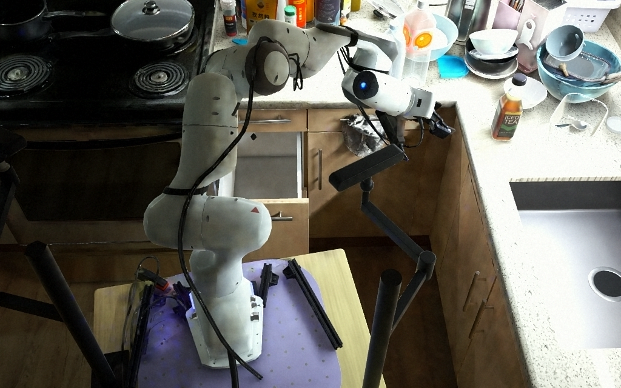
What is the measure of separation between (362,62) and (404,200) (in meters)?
0.95

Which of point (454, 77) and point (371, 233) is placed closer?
point (454, 77)

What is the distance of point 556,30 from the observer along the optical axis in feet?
6.42

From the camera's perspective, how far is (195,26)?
213.3 cm

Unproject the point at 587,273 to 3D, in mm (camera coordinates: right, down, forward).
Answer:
(768, 220, 1734)

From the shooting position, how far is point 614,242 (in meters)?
1.80

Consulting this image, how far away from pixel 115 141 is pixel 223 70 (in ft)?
2.44

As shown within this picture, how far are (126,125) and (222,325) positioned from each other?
2.622ft

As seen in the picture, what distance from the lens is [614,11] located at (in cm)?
219.7

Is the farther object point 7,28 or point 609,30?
point 609,30

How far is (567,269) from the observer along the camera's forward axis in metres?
1.74

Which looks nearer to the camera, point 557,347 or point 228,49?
point 228,49

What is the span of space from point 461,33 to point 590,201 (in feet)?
2.22

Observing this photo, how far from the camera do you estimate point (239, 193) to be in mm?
2283

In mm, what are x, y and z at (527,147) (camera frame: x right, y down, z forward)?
(641, -139, 1843)

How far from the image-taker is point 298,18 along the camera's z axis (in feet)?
7.08

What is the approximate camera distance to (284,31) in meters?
1.33
